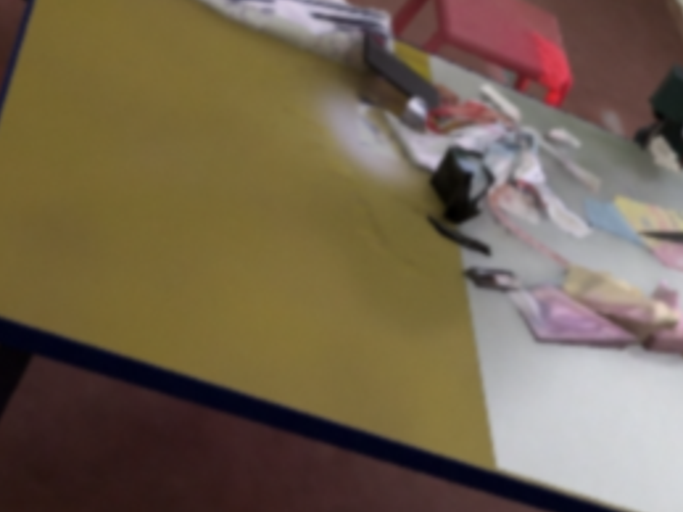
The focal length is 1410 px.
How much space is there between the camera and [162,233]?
1701mm

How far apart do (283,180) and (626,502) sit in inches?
24.07

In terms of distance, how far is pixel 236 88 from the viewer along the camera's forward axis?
199.7 centimetres

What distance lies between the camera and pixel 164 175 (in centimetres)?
178.2

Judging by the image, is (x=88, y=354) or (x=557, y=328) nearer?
(x=88, y=354)

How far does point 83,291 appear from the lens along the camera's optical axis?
1.571m

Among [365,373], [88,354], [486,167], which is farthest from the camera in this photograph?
[486,167]

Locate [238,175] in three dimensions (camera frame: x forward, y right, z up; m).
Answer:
(1.854, -0.134, 0.106)

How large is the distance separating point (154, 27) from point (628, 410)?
851 millimetres

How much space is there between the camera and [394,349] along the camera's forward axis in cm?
174.7

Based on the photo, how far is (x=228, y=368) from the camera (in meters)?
1.590

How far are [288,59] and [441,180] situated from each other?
306 millimetres

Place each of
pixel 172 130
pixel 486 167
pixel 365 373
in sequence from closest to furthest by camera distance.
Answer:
pixel 365 373 < pixel 172 130 < pixel 486 167

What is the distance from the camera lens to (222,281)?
1.691 meters

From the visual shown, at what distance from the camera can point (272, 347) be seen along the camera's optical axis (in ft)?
5.409

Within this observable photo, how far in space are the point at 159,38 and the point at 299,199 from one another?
1.077ft

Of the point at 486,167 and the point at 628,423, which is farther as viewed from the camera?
the point at 486,167

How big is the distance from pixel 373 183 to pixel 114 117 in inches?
14.99

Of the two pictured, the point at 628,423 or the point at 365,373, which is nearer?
the point at 365,373

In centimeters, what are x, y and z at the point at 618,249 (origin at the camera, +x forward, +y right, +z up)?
(217.5, 43.2, 0.9)

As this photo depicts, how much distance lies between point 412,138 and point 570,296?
0.336 meters

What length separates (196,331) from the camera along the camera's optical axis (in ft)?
5.279

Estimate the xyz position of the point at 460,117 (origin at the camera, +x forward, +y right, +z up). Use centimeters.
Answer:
(219.2, 18.5, 21.7)
